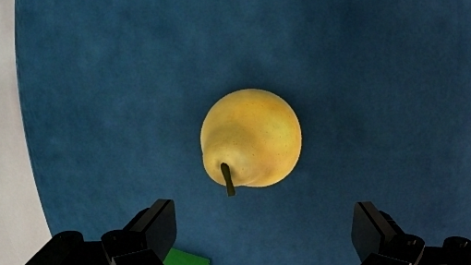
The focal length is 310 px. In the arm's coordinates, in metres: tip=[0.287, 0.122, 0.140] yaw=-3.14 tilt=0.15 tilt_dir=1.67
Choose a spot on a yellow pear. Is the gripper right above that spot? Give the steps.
Yellow pear: at (259, 145)
Going straight down, the gripper lands at: (264, 172)
Offset right in the picture ≈ -0.003 m
Offset up in the picture ≈ 0.019 m
Picture right, in the arm's axes = (cos(yaw), sin(yaw)) = (cos(-3.14), sin(-3.14)) = (-1.000, -0.002)
Picture up, in the arm's axes = (-sin(yaw), cos(yaw)) = (0.002, -1.000)
Move = offset right * picture right + offset up * picture up = -0.003 * (-1.000, -0.002) + 0.019 * (0.002, -1.000) = (0.003, -0.019) m
Goal = tip + move = (0.287, 0.122) + (0.003, -0.019) = (0.290, 0.103) m
Distance to move = sqrt(0.003^2 + (-0.019)^2) = 0.019 m
Lined up (within 0.02 m)? 0.019 < 0.02, so yes
